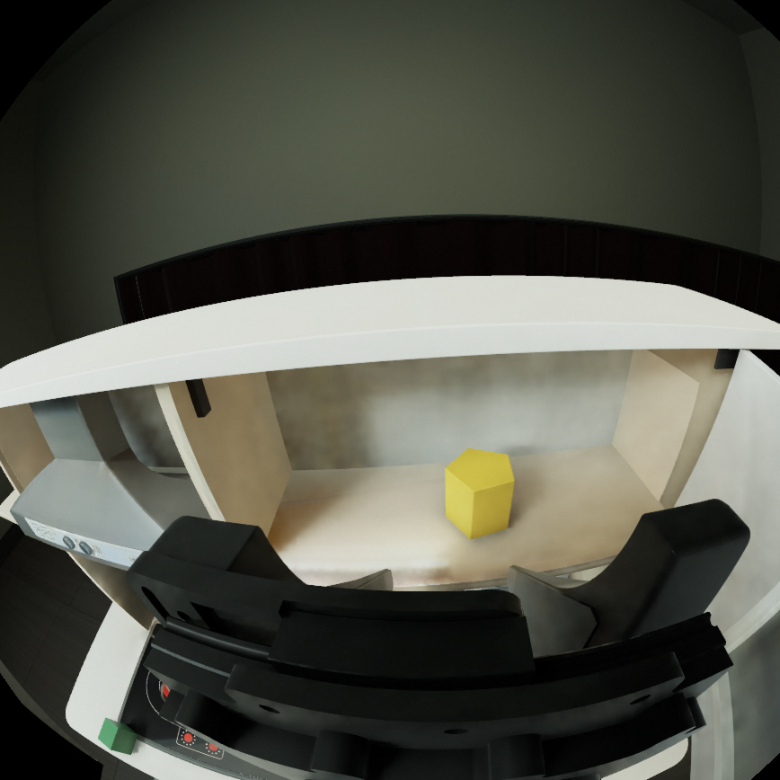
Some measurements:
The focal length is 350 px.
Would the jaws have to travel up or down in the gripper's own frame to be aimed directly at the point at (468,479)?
up
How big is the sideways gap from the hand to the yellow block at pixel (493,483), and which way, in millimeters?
right by 23
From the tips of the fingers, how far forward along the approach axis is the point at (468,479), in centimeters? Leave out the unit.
5.1
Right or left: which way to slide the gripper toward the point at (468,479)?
right
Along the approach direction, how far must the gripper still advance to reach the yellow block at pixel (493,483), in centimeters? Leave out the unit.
4.7
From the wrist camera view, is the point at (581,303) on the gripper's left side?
No
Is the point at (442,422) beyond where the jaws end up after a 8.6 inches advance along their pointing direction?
No
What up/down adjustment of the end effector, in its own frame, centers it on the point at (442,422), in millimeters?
up by 21
